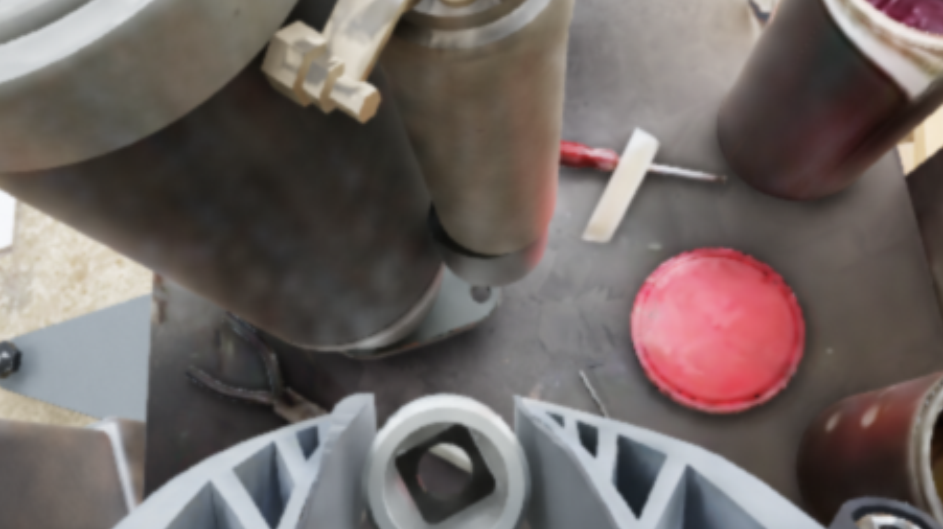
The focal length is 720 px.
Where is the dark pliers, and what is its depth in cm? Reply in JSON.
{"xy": [281, 398], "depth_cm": 48.9}
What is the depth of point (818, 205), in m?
0.494
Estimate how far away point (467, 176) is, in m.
0.233
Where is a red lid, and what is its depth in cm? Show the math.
Pixel: (732, 308)
Opposite edges: (629, 331), (805, 331)
Apparent size = 805 − 629 = 176 px
True size ≈ 11.2 cm
Distance from the camera = focal length × true size ÷ apparent size = 720 × 11.2 ÷ 176 = 45.8 cm
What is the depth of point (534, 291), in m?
0.500
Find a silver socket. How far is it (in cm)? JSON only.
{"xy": [385, 475], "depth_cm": 10.2}
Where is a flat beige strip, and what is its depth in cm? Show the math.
Pixel: (628, 174)
Opposite edges: (595, 242), (649, 133)
Apparent size = √((649 − 595)² + (242 − 133)²) = 122 px
True size ≈ 8.4 cm
Distance from the camera = focal length × true size ÷ apparent size = 720 × 8.4 ÷ 122 = 49.6 cm
